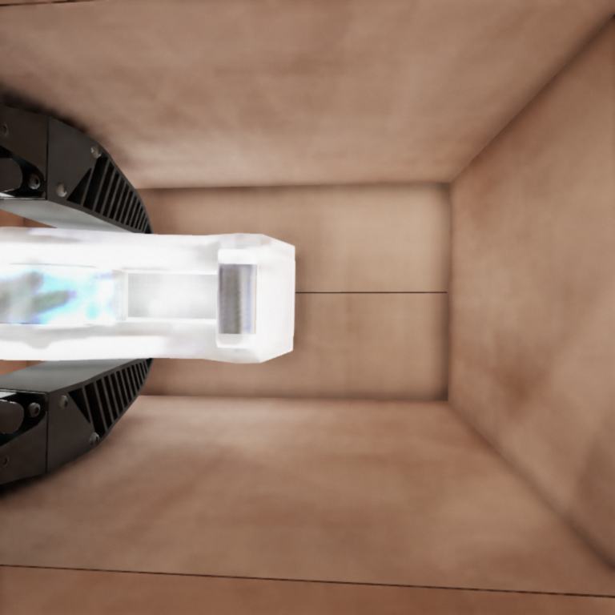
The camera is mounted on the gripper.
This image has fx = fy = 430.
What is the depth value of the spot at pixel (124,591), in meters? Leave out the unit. 0.073
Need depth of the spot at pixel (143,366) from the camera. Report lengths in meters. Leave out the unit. 0.167
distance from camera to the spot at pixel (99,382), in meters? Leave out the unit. 0.141
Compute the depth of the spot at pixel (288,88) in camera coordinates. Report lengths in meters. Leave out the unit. 0.108
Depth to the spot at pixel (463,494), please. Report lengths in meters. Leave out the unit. 0.108
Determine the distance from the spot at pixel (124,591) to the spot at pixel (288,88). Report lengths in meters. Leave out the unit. 0.111
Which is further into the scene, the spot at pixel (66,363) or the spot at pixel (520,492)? spot at pixel (66,363)
